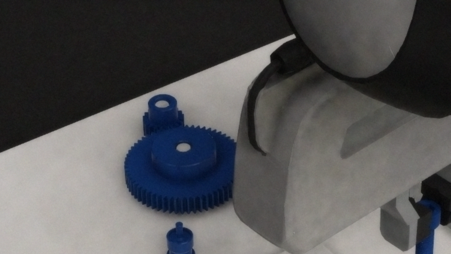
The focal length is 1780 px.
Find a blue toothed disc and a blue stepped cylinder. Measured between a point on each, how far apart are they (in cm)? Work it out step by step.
Blue toothed disc: at (162, 179), depth ≈ 91.8 cm
Blue stepped cylinder: at (179, 238), depth ≈ 85.9 cm
Difference in the image plane ≈ 3.1 cm
Depth difference = 91.8 − 85.9 = 5.9 cm
Total distance = √(difference in the image plane² + depth difference²) = √(3.1² + 5.9²) = 6.7 cm
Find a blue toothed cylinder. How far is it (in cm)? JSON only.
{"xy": [170, 114], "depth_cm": 94.7}
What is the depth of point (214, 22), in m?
1.057
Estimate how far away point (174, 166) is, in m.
0.910
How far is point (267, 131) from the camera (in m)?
0.685
